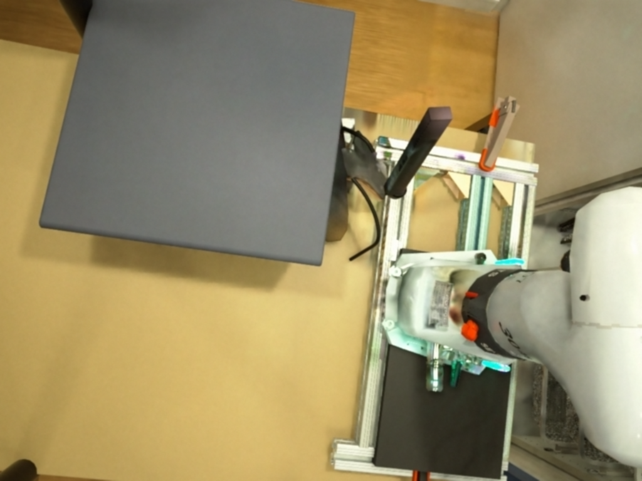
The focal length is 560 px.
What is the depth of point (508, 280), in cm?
69.9
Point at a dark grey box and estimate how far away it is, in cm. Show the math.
Pixel: (256, 96)
Edge pixels: (68, 100), (339, 137)
Size in the image = √((339 − 68)² + (137 − 100)²) = 274 px
Physical size ≈ 33.5 cm
Depth = focal length × physical size ÷ size in the image = 560 × 33.5 ÷ 274 = 68.5 cm
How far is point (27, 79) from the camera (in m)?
0.826
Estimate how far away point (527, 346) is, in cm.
62.3
